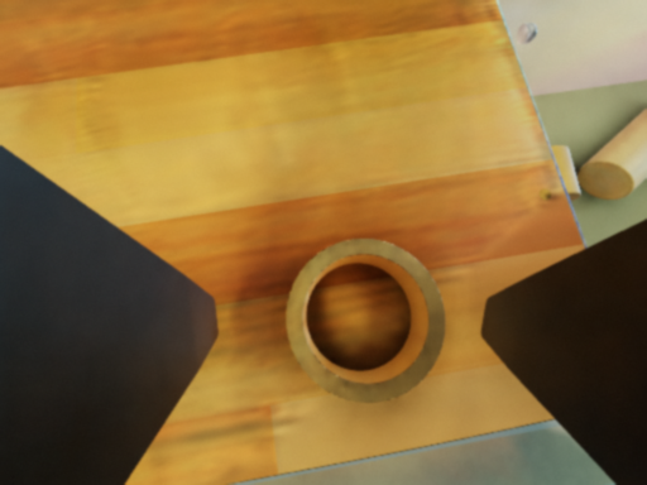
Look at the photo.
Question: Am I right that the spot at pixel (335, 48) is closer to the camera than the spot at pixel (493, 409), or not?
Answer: No.

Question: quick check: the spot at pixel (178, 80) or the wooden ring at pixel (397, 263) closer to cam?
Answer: wooden ring at pixel (397, 263)

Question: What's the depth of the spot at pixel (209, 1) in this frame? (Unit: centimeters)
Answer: 11.9

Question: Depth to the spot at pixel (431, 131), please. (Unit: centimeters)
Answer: 10.6

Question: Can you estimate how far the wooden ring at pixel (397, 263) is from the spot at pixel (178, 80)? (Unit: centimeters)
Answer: 10.2

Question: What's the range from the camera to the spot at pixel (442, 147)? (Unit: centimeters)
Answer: 10.5

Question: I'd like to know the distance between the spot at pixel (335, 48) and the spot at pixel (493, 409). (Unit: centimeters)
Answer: 13.2

